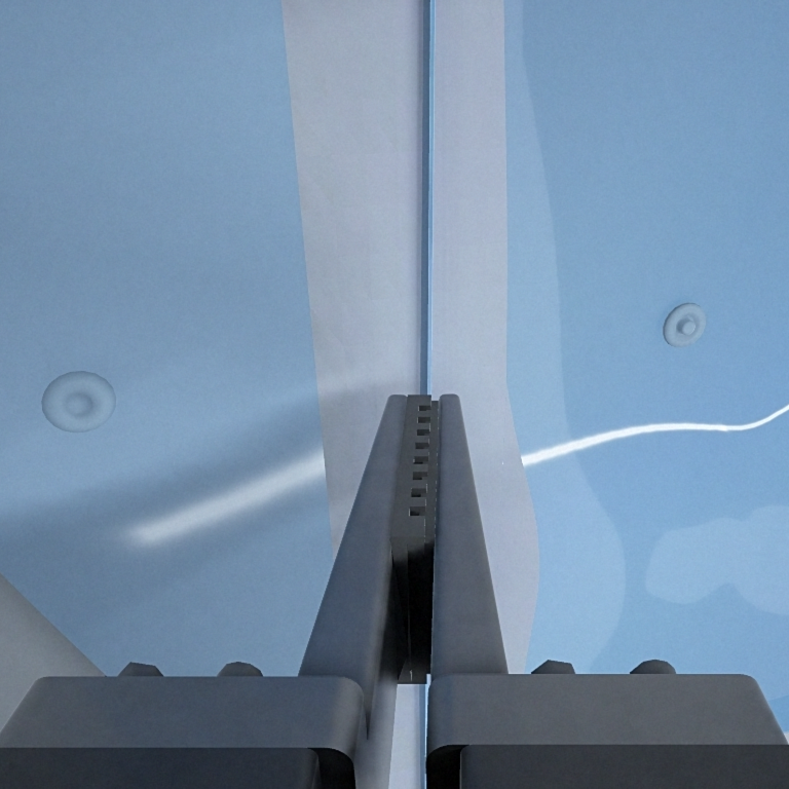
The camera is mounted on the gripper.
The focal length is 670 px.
How should the TCP move, along its own three axes, to reach the surface at (307, 589)? In m, please. left by 0.03; down by 0.05; forward by 0.02
In this image, is the surface at (297, 112) less than 0.08m from the tips of the fingers? Yes.
can u tell if the surface at (328, 543) is left or right of gripper left
What depth does the camera see the surface at (328, 543) at? In m, please. 0.15
